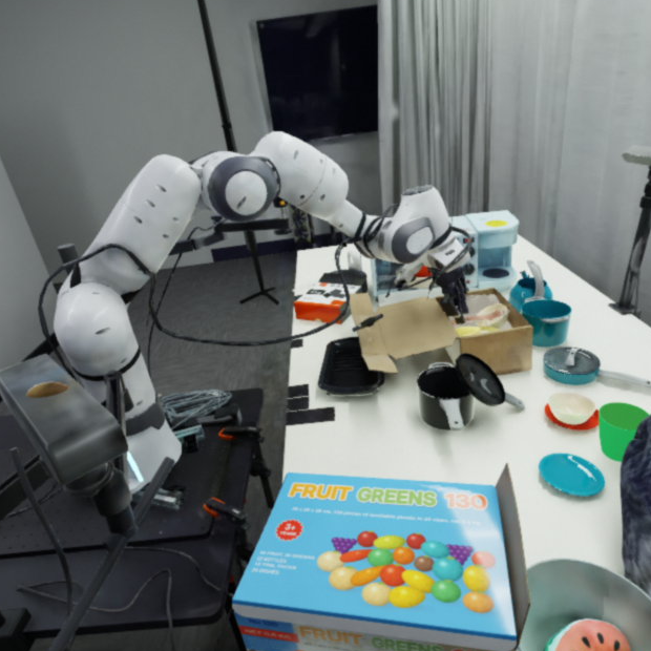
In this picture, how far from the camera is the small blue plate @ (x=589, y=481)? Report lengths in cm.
78.1 centimetres
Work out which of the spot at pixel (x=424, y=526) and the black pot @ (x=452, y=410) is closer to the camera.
the spot at pixel (x=424, y=526)
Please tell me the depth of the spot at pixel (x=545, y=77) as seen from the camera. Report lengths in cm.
209.8 centimetres
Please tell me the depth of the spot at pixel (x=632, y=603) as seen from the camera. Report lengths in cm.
53.7 centimetres
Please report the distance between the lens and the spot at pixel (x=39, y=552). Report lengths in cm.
84.8 centimetres
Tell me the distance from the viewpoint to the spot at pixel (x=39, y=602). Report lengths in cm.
76.8 centimetres
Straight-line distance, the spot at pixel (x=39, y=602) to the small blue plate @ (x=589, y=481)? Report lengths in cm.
91.8 centimetres
